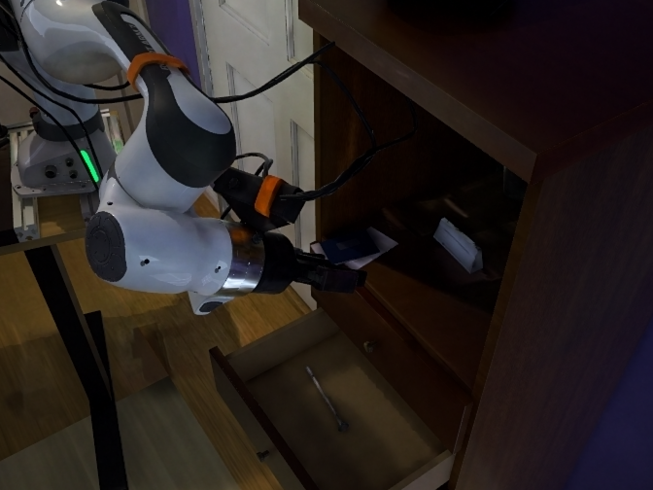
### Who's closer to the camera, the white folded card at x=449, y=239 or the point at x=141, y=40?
The point at x=141, y=40

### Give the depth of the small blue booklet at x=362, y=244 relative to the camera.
102.7 centimetres

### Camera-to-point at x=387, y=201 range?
109.1 centimetres

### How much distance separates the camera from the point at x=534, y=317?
77.6 centimetres

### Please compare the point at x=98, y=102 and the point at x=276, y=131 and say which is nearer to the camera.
The point at x=98, y=102

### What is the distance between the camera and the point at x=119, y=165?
72.8 centimetres

